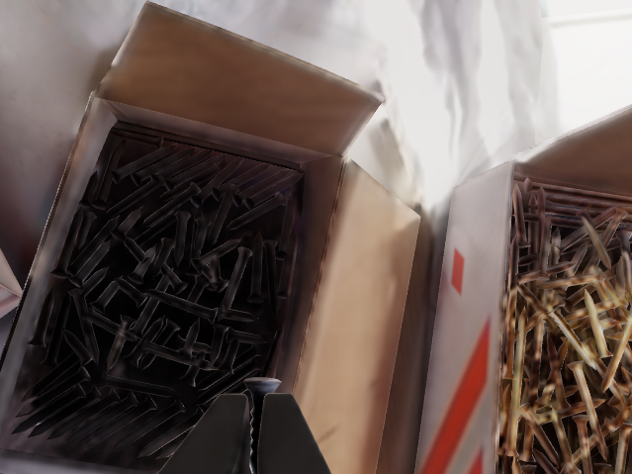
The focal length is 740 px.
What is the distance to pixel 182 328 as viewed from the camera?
0.232 meters

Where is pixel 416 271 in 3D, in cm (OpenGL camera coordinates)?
(3.8, -1.3, -28.2)

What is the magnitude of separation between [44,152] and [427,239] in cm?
14.4

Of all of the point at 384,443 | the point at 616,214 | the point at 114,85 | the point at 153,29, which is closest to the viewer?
the point at 153,29

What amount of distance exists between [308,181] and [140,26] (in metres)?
0.088

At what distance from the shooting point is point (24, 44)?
0.877 ft

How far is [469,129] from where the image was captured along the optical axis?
294 millimetres

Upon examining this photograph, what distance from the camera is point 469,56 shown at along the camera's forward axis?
0.291m

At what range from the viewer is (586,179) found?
240 millimetres

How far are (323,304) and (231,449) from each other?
0.128 metres

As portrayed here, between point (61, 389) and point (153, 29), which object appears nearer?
point (153, 29)

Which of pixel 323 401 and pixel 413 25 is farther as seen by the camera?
pixel 413 25

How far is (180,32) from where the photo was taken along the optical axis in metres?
0.190

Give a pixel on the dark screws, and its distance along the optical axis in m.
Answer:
(151,321), 0.231 m

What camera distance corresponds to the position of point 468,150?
293 mm

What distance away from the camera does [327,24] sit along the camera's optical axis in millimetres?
286

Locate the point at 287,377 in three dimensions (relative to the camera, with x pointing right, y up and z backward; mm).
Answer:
(-9, -42, -221)

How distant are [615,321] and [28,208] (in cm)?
20.0
